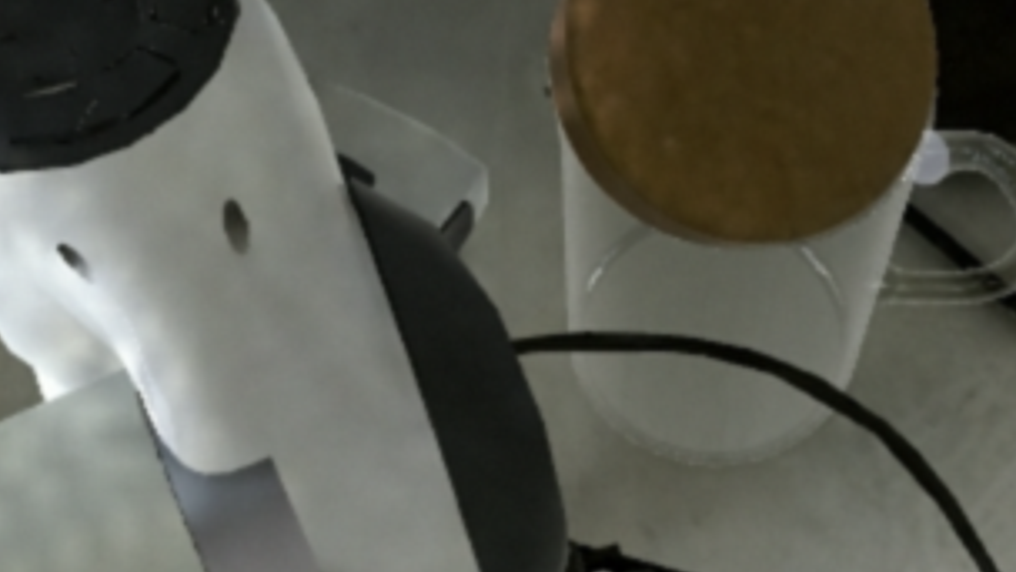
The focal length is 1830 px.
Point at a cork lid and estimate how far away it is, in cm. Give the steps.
Pixel: (680, 105)
Edge pixels: (548, 46), (935, 46)
Apparent size = 935 - 548 = 387 px
Actual size ≈ 11.5 cm
Depth = focal length · actual size / apparent size = 1830 · 11.5 / 387 = 54.4 cm
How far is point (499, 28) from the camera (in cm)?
80.2
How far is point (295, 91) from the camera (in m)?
0.364
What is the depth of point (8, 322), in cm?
38.7
